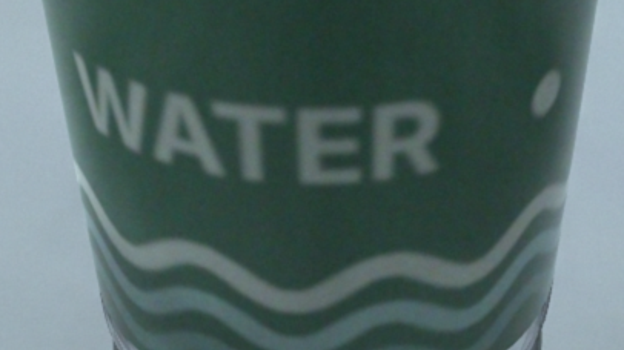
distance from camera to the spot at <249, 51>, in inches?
2.9 inches

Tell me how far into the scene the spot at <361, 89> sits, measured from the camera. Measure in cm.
7.6 centimeters

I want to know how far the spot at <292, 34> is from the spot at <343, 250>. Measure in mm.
24 millimeters

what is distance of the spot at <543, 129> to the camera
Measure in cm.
8.9 centimeters

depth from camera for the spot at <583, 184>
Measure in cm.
24.1 centimeters

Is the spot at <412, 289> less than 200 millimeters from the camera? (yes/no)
yes

